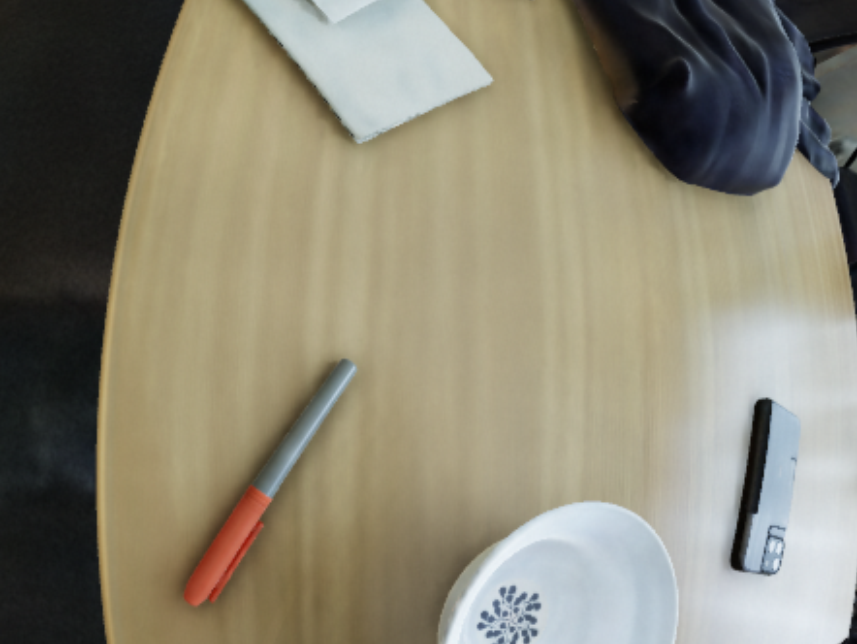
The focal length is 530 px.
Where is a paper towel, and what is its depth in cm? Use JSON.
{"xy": [384, 63], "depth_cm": 27.1}
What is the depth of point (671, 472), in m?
0.343
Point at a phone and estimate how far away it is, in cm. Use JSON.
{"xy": [770, 419], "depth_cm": 38.1}
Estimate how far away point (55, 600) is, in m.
0.744
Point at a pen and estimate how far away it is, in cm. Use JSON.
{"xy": [313, 414], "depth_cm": 23.9}
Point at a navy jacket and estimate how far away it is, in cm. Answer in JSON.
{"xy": [716, 22], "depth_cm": 34.2}
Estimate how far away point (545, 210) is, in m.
0.317
